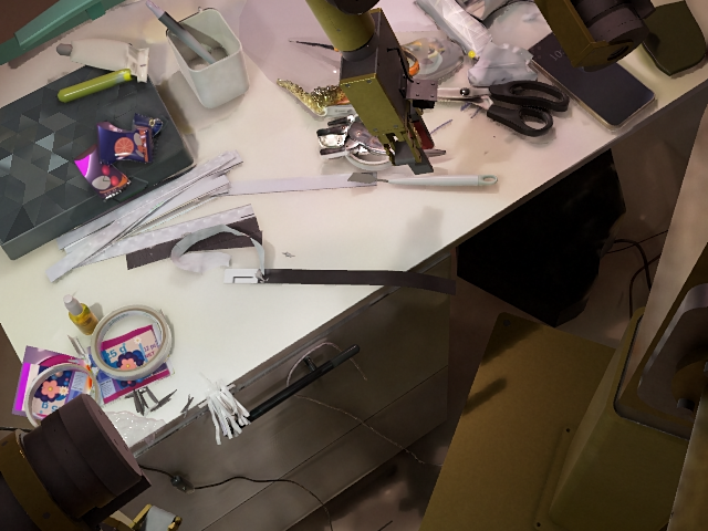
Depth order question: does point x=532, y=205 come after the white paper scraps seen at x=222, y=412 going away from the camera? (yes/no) yes
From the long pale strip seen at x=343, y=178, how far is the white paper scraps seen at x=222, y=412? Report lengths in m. 0.34 meters
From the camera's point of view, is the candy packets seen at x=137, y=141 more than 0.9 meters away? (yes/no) yes
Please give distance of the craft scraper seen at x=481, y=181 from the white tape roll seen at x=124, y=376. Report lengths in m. 0.49 meters
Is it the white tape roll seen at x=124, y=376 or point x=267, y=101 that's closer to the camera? the white tape roll seen at x=124, y=376
